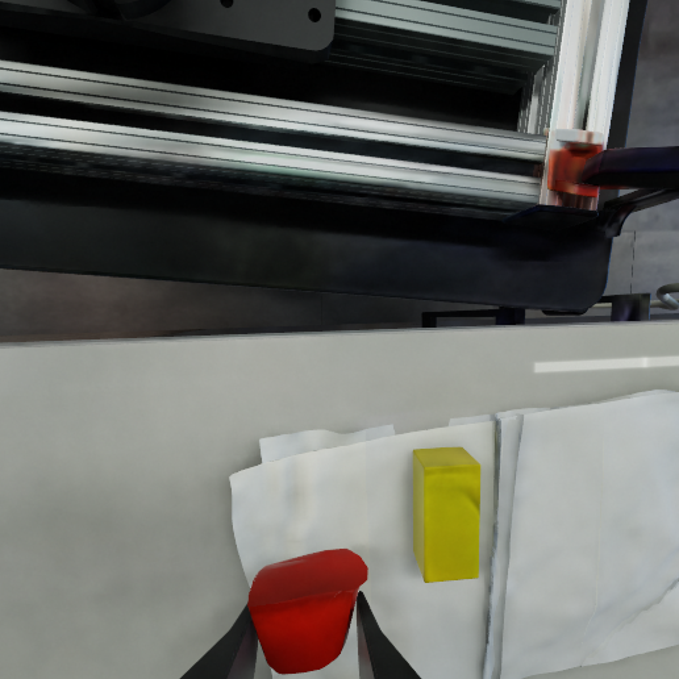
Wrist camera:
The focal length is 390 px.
What is the length of the yellow block near <454, 478> at its widest or tallest, whichever is longer, in mm? Tell me briefly.
Answer:
The true length of the yellow block near <454, 478>, not its pixel size, is 68 mm.
How much is the width of the red toy near <319, 598>, in mm? Tell me briefly.
Answer:
The real width of the red toy near <319, 598> is roughly 43 mm.
Jaw opening for the yellow block near <454, 478>, in mm? Tell me briefly.
Answer:
The yellow block near <454, 478> has a width of 35 mm.
Tell me the distance between the yellow block near <454, 478> and the red toy near <319, 598>. Give it in mm. Tell me briefly.
Answer:
The yellow block near <454, 478> and the red toy near <319, 598> are 85 mm apart.
Guess how far the yellow block near <454, 478> is from the lens. Give it in mm. Tell me briefly.
Answer:
The depth of the yellow block near <454, 478> is 196 mm.
